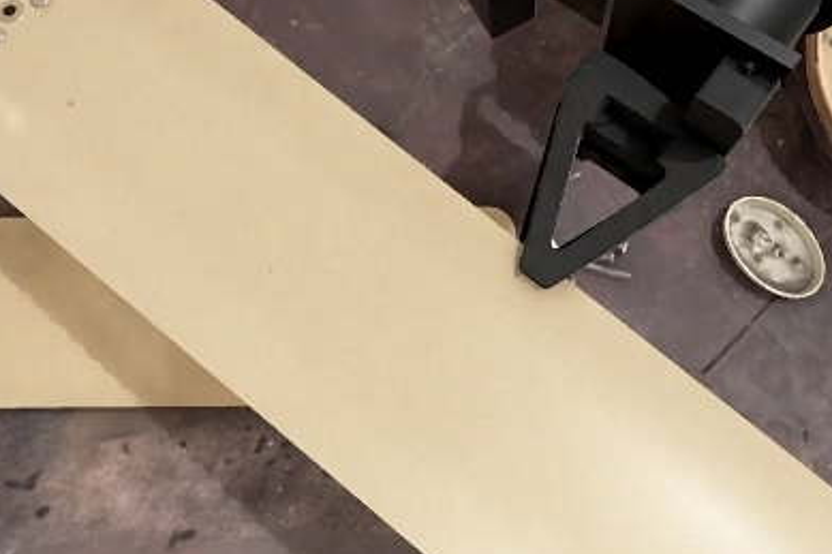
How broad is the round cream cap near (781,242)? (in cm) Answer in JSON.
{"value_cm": 8.8}

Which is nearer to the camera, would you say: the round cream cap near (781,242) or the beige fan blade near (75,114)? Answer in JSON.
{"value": "beige fan blade"}

